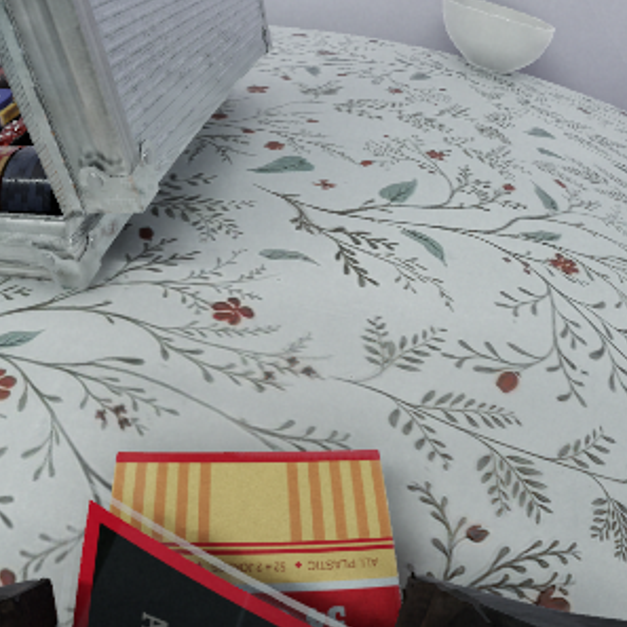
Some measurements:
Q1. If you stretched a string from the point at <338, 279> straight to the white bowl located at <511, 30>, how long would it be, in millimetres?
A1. 383

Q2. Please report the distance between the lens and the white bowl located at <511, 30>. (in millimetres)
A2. 413

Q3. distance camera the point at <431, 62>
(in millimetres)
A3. 463

